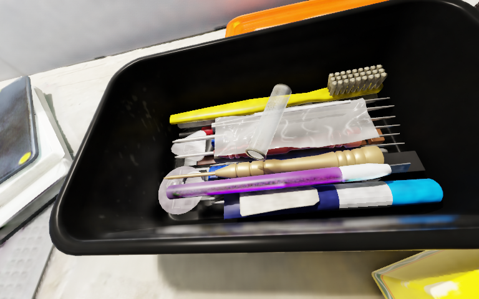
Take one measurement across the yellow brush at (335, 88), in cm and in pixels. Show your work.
Actual span ≈ 1.7 cm
Endpoints: (333, 74), (338, 99)
Apparent span = √((338 - 333)² + (99 - 74)²) = 25 px
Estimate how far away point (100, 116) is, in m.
0.104
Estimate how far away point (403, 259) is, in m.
0.094
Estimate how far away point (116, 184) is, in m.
0.103
